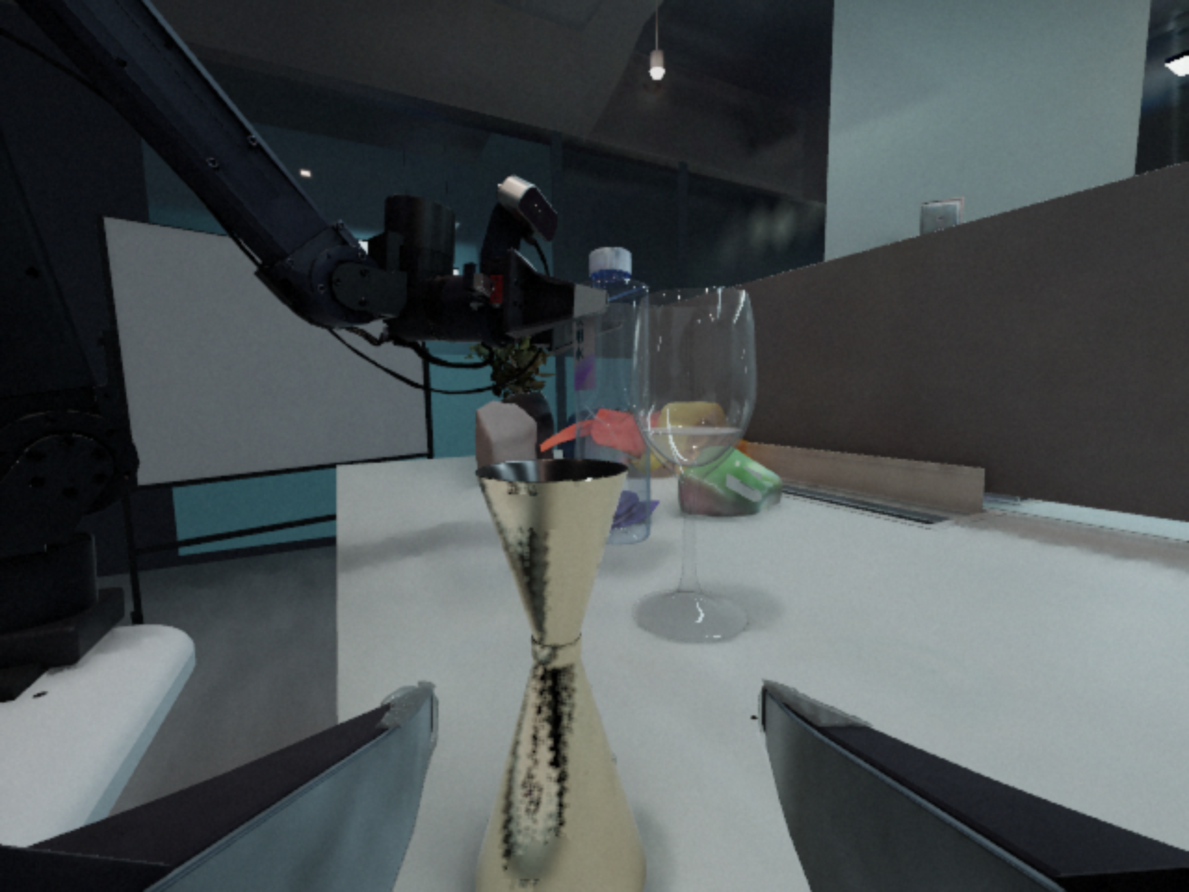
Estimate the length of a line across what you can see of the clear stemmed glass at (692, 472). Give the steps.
Actual size ~ 20.2 cm
Endpoints: (692, 288), (692, 641)
Size in the image = 641 - 288 = 353 px
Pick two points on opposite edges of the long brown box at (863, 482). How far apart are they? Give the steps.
Actual size ~ 6.4 cm
Endpoints: (862, 501), (867, 455)
Size in the image = sqrt((867 - 862)**2 + (501 - 455)**2) = 46 px
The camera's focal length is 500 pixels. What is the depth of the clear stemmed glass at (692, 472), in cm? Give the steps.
Depth = focal length * actual size / size in the image = 500 * 20.2 / 353 = 28.6 cm
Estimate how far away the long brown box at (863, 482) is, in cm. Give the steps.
Depth = focal length * actual size / size in the image = 500 * 6.4 / 46 = 69.6 cm
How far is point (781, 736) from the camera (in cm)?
8.2
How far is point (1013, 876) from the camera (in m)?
0.041
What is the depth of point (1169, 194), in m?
0.452
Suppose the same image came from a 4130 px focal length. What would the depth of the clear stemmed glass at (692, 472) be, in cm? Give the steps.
Depth = focal length * actual size / size in the image = 4130 * 20.2 / 353 = 236.3 cm
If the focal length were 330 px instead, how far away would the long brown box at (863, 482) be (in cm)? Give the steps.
Depth = focal length * actual size / size in the image = 330 * 6.4 / 46 = 45.9 cm
